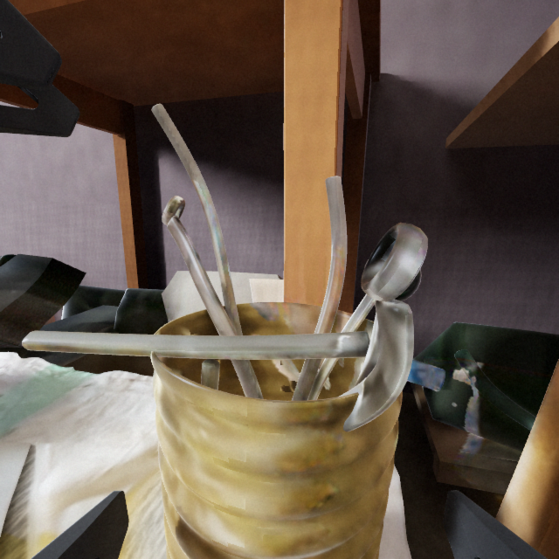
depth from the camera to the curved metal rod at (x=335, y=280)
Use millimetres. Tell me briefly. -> Roughly 148 mm.
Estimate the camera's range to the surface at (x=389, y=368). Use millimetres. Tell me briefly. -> I'd say 68 mm.
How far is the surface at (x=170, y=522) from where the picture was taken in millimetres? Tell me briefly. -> The camera is 102 mm from the surface at (x=170, y=522).
